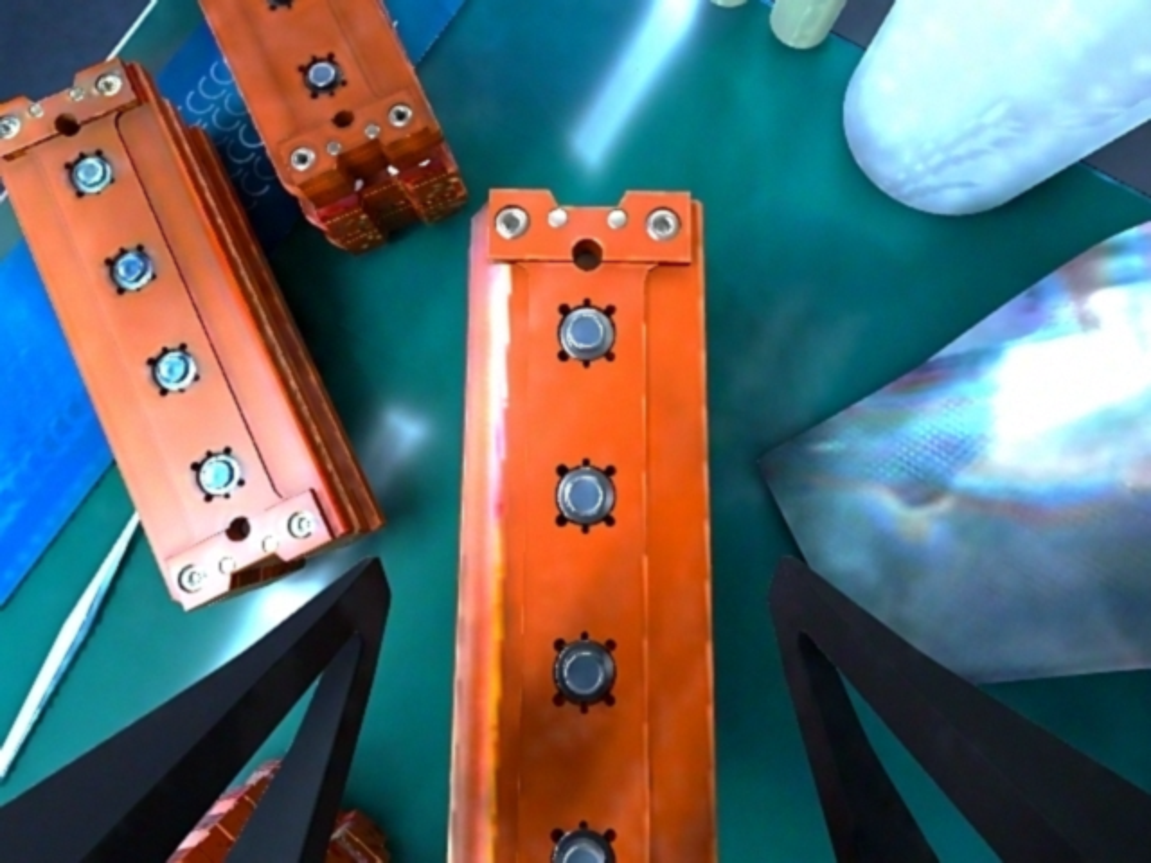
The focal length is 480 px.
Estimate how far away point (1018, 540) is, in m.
0.171
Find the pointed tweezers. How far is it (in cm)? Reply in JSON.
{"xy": [17, 738], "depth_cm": 18.9}
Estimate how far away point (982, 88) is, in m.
0.163
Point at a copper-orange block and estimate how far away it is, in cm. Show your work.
Position in the image: (337, 80)
Edges: (248, 110), (397, 42)
Size in pixels = sqrt((397 - 248)^2 + (110 - 42)^2) = 164 px
True size: about 6.0 cm
Depth = focal length * true size / size in pixels = 480 * 6.0 / 164 = 17.6 cm
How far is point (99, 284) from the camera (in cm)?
16.6
